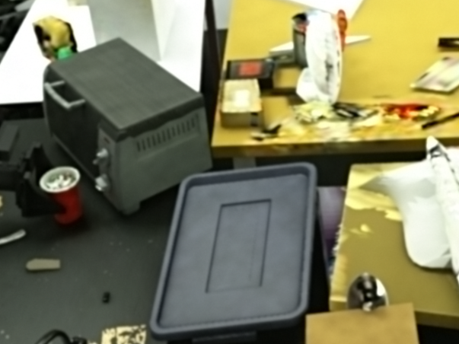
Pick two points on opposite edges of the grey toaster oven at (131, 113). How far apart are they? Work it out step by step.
Real size ≈ 29.3 cm
Opposite edges: (77, 163), (174, 75)
Size in pixels = √((174 − 77)² + (163 − 75)²) = 131 px
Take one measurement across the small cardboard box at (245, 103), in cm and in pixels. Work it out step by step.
Real size ≈ 9.9 cm
Opposite edges: (219, 103), (261, 103)
Size in pixels = 261 − 219 = 42 px
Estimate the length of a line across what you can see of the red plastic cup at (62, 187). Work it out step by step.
Real size ≈ 11.2 cm
Opposite edges: (54, 169), (77, 218)
Size in pixels = √((77 − 54)² + (218 − 169)²) = 54 px
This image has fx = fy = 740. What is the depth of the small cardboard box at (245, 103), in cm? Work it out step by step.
Depth = focal length × real size / size in pixels = 740 × 9.9 / 42 = 174.4 cm
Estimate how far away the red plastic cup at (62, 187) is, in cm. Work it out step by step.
Depth = focal length × real size / size in pixels = 740 × 11.2 / 54 = 153.5 cm
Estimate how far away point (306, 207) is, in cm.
123.4
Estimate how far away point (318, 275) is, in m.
1.21
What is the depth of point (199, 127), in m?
1.52
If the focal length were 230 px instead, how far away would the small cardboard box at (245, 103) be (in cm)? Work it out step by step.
Depth = focal length × real size / size in pixels = 230 × 9.9 / 42 = 54.2 cm
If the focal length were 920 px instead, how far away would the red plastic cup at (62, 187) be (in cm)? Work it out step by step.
Depth = focal length × real size / size in pixels = 920 × 11.2 / 54 = 190.8 cm
